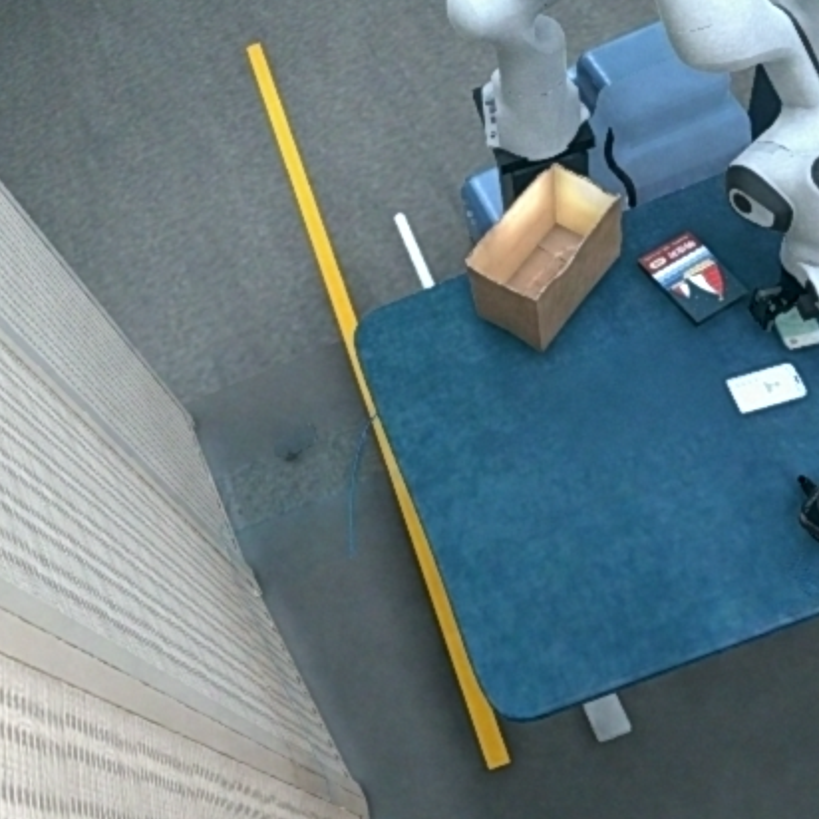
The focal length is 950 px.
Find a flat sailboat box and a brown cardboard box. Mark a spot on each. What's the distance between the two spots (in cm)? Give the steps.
Flat sailboat box: pixel (684, 285), depth ~ 149.1 cm
Brown cardboard box: pixel (579, 229), depth ~ 159.6 cm
Gap across the image ~ 16.9 cm
Depth gap = 159.6 - 149.1 = 10.5 cm
Straight-line distance = sqrt(gap across the image**2 + depth gap**2) = sqrt(16.9**2 + 10.5**2) = 19.9 cm
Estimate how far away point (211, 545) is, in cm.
194.0
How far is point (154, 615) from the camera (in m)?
1.210
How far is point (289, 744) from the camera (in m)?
1.532
